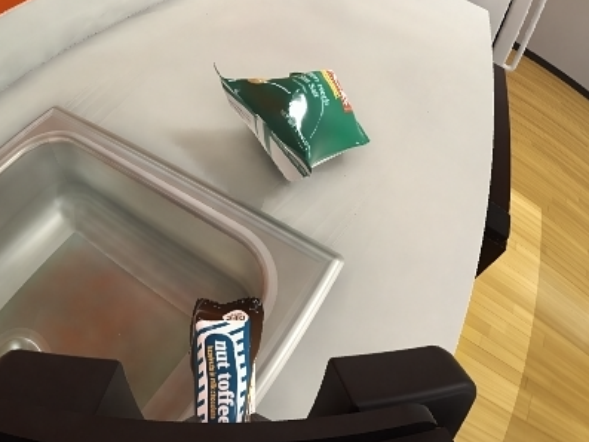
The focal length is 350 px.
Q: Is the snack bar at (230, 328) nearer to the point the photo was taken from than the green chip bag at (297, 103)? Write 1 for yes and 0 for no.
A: 1
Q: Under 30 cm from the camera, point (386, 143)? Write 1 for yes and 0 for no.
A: 0
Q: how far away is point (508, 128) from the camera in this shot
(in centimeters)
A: Depth: 53.5 cm.
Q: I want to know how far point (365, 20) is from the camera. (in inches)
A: Looks like 23.3 in.
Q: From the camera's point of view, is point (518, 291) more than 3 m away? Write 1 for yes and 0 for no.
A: 0
